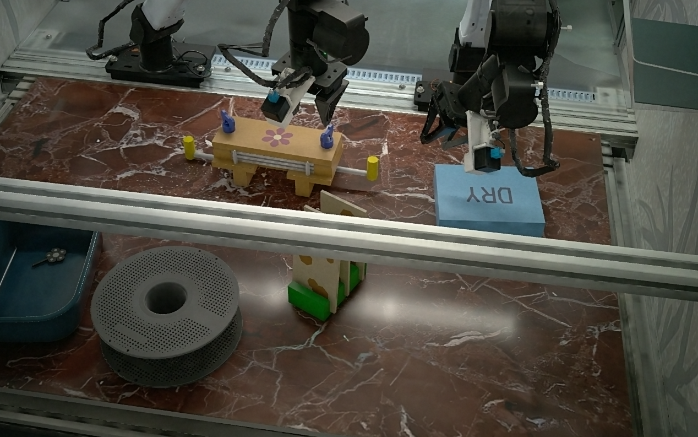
Q1. between the slotted green block at pixel [299, 293] and the flower press at pixel [302, 183] which is further from camera
A1. The flower press

Q2. hey which is further back, the spot at pixel [83, 8] or the spot at pixel [284, 63]
A2. The spot at pixel [83, 8]

Q3. Between the slotted green block at pixel [299, 293] and the flower press at pixel [302, 183], what's the distance?
A3. 24.3 centimetres

Q4. Measure the straight-line distance from the spot at pixel [674, 419] to the dark grey round spool at pixel [147, 309].
A4. 72.8 centimetres

Q5. Estimate how far from the lens the dark grey round spool at pixel [147, 309] is.
A5. 107.1 centimetres

Q6. For this image, determine the depth of the spot at pixel [674, 419].
A6. 108.4 centimetres

